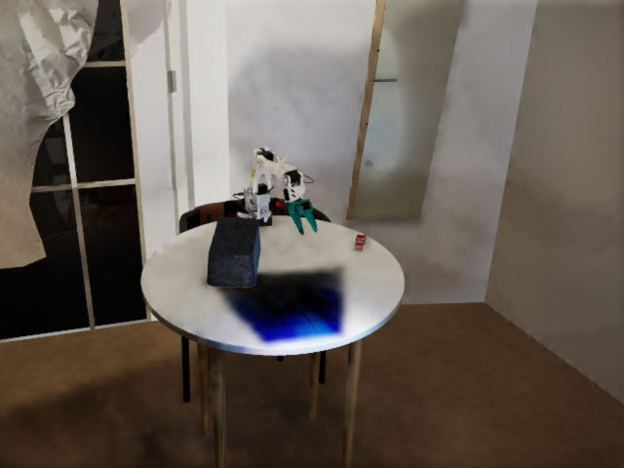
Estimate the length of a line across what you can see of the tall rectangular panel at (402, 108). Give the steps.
Real span ≈ 32.7 cm
Opposite edges: (362, 103), (441, 114)
Span in the image = sqrt((441 - 362)^2 + (114 - 103)^2) = 80 px
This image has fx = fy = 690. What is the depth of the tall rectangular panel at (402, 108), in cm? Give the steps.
Depth = focal length * real span / span in the image = 690 * 32.7 / 80 = 282.0 cm
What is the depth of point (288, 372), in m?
2.70
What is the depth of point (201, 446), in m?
2.33
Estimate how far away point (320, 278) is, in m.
1.91
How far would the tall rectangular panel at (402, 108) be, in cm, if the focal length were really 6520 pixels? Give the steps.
Depth = focal length * real span / span in the image = 6520 * 32.7 / 80 = 2665.1 cm
